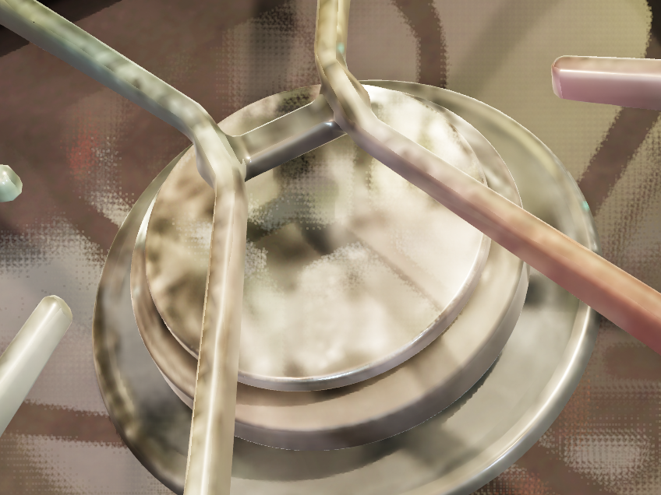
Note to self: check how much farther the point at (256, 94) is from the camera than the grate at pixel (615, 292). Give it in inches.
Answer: 4 inches
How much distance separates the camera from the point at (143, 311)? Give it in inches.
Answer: 14 inches
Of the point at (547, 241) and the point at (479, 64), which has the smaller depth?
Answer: the point at (547, 241)
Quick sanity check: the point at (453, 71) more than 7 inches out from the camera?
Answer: yes
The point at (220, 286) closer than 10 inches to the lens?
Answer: no
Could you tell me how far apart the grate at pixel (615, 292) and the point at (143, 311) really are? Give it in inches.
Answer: 4 inches
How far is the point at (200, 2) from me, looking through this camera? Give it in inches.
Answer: 17 inches
